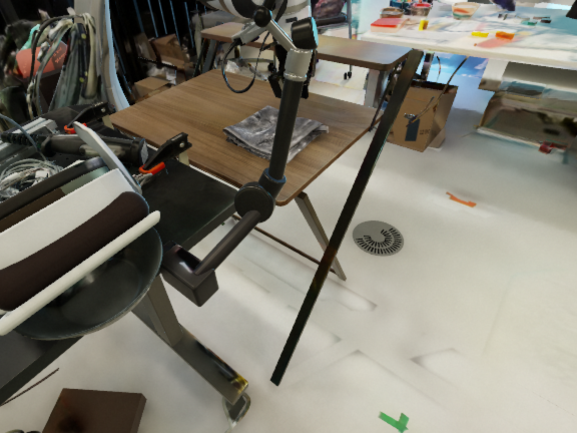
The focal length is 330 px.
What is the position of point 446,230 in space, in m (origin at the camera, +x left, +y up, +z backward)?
(-0.693, -0.060, -1.578)

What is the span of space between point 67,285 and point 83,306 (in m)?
0.084

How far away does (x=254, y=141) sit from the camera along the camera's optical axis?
2.428 feet

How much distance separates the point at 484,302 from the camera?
130.7cm

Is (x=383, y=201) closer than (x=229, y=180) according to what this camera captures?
No

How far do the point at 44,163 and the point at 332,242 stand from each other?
0.696 meters

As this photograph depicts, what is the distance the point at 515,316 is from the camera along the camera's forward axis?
4.161 feet

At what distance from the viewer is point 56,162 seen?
570 mm

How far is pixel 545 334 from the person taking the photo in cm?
122.1

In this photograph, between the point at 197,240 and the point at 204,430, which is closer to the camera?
the point at 197,240

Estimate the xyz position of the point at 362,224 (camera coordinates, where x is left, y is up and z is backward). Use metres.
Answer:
(-0.334, -0.034, -1.600)

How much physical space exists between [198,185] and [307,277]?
90.9 cm

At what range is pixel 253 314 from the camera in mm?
1240

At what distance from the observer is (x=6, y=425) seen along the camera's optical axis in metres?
0.932

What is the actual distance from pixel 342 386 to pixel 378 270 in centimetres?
50.0

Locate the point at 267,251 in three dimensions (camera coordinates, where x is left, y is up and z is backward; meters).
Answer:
(0.097, -0.152, -1.470)

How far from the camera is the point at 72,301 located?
1.225 feet

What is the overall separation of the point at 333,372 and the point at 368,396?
11.9cm

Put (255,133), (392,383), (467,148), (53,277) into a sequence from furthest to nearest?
(467,148) > (392,383) > (255,133) > (53,277)

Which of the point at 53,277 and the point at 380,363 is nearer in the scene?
the point at 53,277

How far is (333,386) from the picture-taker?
1.065m

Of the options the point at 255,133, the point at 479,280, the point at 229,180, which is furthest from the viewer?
the point at 479,280

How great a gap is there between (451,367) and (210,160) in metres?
0.997
